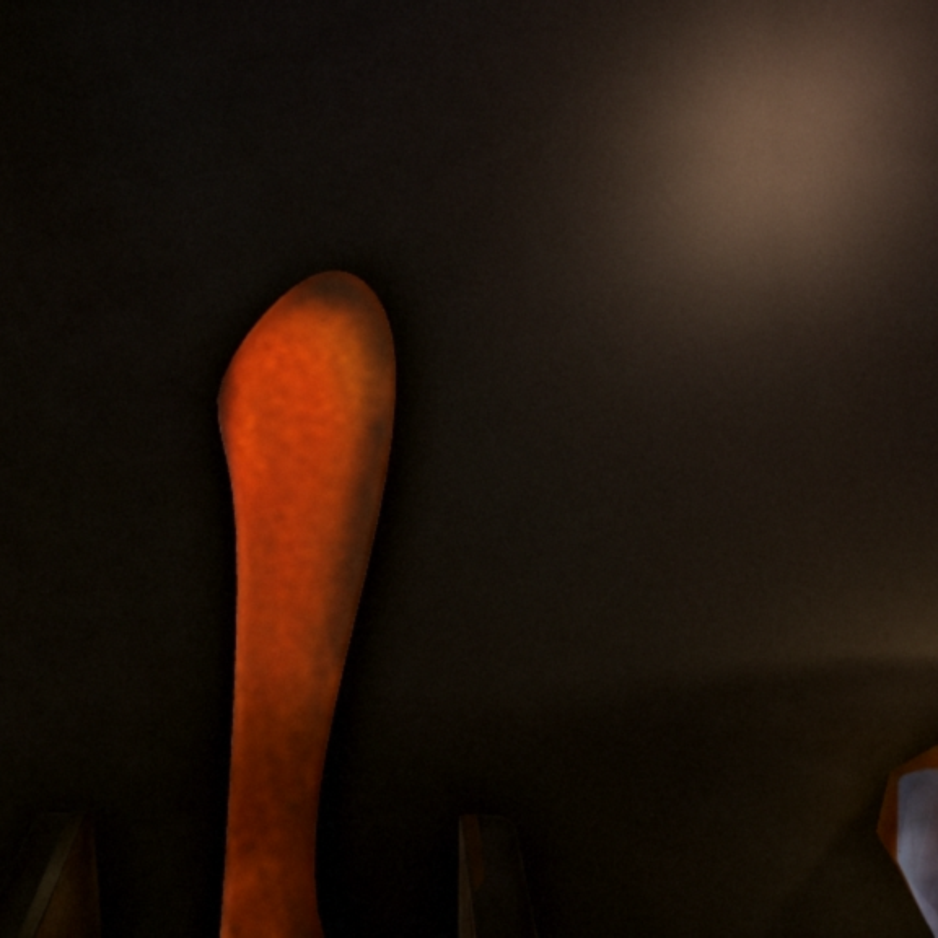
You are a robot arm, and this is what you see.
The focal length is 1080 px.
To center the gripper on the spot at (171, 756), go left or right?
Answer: left
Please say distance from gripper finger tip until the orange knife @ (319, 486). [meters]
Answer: 0.054 meters
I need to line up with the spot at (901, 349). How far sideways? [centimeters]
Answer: 9.5 centimeters to the right
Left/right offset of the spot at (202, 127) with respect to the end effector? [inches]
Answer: 0.7 inches to the left
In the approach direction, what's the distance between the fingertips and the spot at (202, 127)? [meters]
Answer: 0.075 meters
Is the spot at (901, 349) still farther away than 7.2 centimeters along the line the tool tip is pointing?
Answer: no
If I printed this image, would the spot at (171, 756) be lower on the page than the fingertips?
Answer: no
